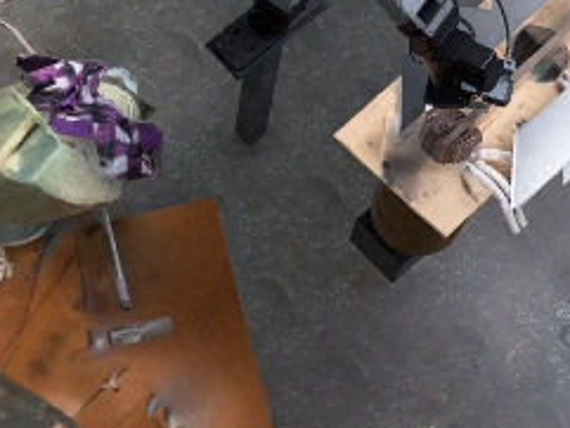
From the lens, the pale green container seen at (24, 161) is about 3.15 m away.
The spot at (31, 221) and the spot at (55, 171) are 0.16 m apart.
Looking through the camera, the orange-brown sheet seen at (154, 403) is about 3.32 m away.
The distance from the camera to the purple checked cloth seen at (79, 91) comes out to 3.27 m.
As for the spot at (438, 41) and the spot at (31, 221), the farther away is the spot at (31, 221).
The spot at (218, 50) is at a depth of 2.99 m.
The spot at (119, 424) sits 3.30 m from the camera.
